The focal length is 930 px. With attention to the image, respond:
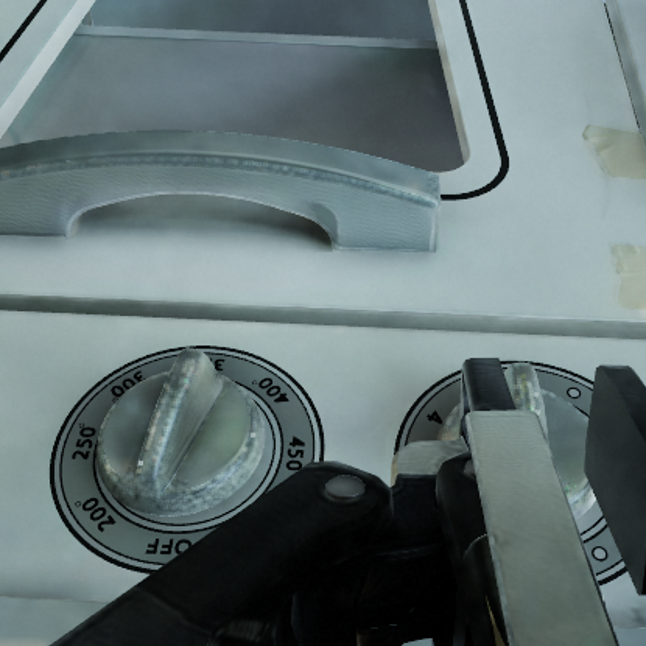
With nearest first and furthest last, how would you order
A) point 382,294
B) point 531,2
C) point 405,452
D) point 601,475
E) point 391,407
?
1. point 405,452
2. point 601,475
3. point 391,407
4. point 382,294
5. point 531,2

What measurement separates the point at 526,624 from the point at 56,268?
0.188 metres

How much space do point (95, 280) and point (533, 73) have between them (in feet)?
0.520

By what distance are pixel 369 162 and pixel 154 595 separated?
15.6 centimetres

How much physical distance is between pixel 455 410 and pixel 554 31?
174mm

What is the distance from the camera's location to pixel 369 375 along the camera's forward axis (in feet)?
0.724

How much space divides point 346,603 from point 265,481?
8.5cm

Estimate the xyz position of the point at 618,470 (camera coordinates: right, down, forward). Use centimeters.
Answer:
(4.7, 2.4, 14.8)

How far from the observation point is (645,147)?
276mm

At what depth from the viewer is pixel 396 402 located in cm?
21.5

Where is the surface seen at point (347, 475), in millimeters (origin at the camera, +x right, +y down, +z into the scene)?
(3, 19, 120)

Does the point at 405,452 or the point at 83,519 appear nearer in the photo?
the point at 405,452

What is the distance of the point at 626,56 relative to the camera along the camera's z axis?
0.313m

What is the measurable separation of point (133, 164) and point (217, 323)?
0.044 meters

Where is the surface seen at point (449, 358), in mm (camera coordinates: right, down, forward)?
(30, 9, 224)

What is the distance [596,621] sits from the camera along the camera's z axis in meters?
0.082

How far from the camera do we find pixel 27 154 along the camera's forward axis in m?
0.237

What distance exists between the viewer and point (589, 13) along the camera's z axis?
0.328 m

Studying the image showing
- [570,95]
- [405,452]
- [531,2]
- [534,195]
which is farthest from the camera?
[531,2]

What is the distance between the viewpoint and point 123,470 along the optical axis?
19.6cm

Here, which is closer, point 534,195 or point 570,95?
point 534,195

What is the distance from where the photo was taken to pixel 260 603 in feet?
0.328

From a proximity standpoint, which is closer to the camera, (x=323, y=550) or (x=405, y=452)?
(x=323, y=550)
